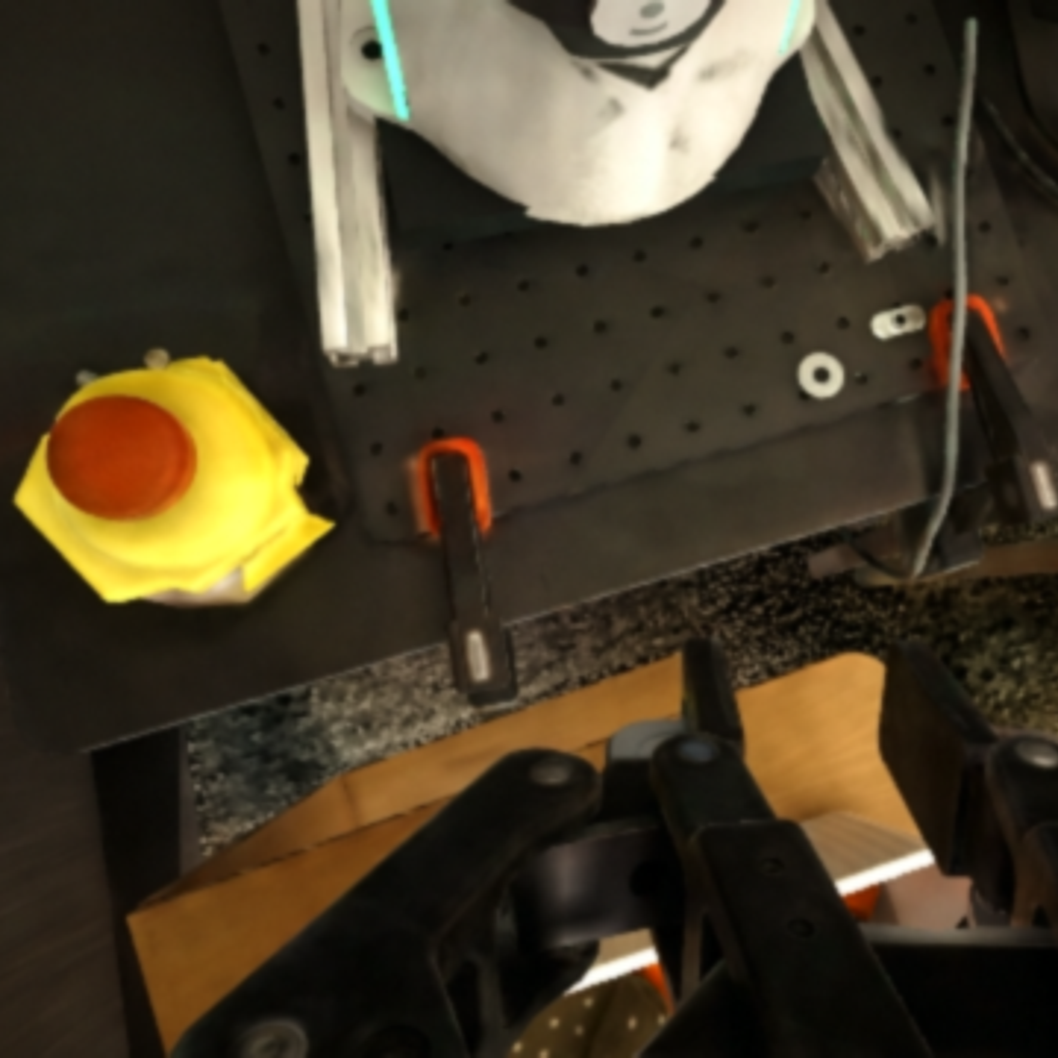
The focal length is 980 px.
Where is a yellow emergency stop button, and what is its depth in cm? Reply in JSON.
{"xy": [198, 480], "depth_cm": 32.8}
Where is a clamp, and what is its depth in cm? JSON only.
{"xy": [471, 603], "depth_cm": 35.8}
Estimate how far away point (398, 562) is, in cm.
40.1
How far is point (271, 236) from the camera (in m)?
0.413
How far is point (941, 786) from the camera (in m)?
0.141
